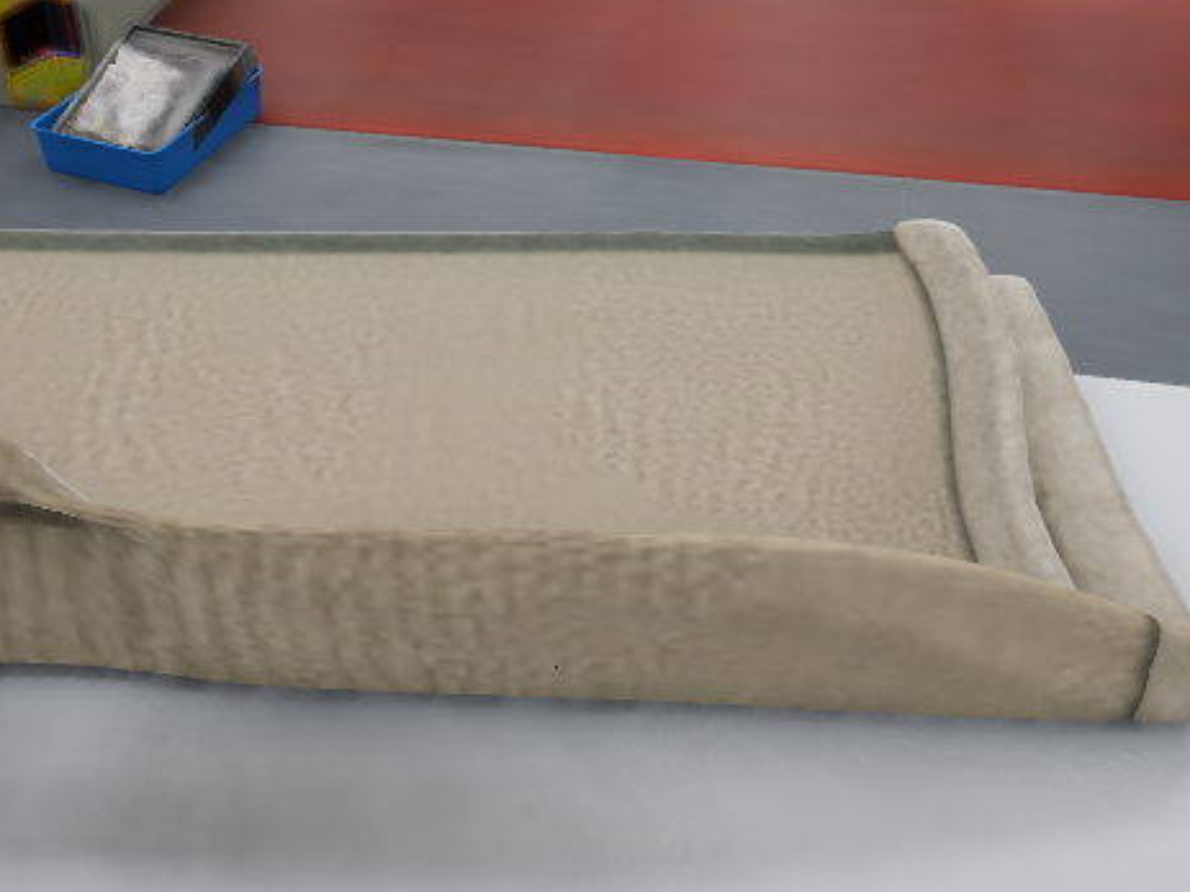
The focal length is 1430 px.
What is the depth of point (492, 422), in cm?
27.7
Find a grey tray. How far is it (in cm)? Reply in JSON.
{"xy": [206, 96], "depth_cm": 198.0}
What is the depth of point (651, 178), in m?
1.961
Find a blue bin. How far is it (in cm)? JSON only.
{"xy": [240, 114], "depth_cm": 207.4}
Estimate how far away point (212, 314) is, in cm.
30.7
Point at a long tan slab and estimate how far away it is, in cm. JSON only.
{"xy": [641, 399], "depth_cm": 28.1}
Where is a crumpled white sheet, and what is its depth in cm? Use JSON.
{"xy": [137, 78], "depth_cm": 197.7}
